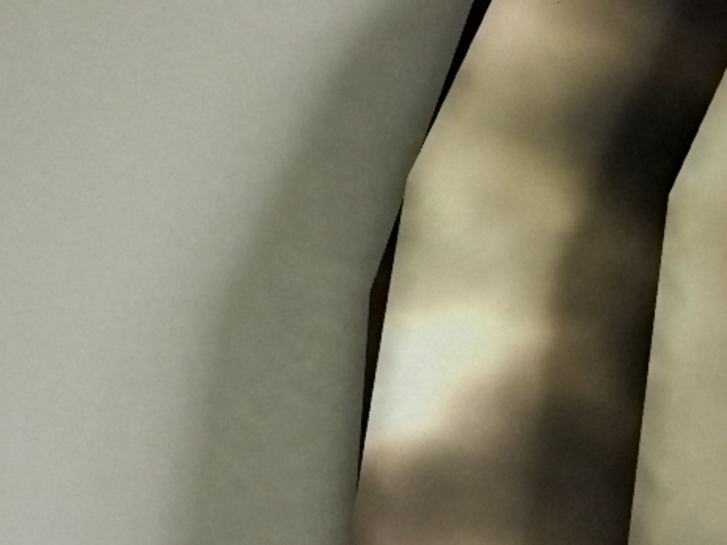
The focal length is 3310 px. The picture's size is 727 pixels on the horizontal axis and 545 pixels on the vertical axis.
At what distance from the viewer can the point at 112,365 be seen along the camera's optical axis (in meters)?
0.360

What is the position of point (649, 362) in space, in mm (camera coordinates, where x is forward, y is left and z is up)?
(341, -29, -9)

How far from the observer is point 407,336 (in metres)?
0.341

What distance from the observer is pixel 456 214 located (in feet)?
1.148

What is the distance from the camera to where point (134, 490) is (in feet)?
1.149

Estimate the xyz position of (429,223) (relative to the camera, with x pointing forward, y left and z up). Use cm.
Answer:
(34.9, -0.7, 0.5)

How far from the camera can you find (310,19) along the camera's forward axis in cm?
38.6

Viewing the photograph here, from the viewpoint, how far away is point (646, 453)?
0.325 meters

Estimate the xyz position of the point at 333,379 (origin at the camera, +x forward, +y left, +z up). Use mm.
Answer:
(356, 3, -11)

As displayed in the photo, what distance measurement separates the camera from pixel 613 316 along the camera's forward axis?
34.4 centimetres

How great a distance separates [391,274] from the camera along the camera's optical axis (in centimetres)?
34.6

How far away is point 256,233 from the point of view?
0.368 metres
